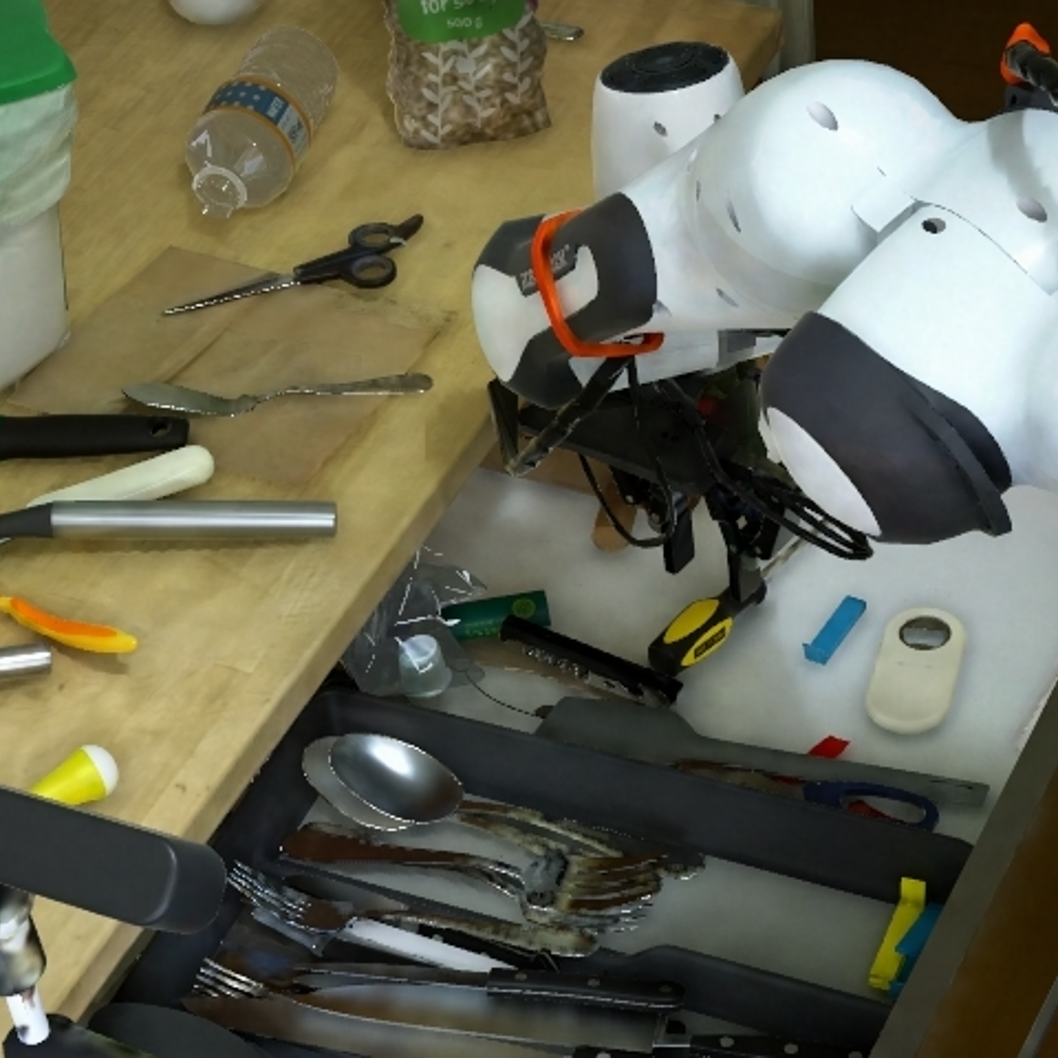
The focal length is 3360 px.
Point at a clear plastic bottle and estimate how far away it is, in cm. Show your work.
Pixel: (252, 133)
Endpoints: (216, 88), (310, 145)
Span in pixels = sqrt((310 - 216)^2 + (145 - 88)^2) = 110 px
Actual span: about 7.0 cm
Distance from the camera = focal length * actual span / span in pixels = 3360 * 7.0 / 110 = 213.8 cm
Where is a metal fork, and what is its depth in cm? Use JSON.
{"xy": [311, 845], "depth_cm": 191.8}
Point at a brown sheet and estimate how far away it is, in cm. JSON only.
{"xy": [267, 355], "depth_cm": 198.6}
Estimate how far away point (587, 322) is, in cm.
158.3
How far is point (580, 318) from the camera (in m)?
1.587
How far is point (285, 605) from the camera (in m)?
1.818
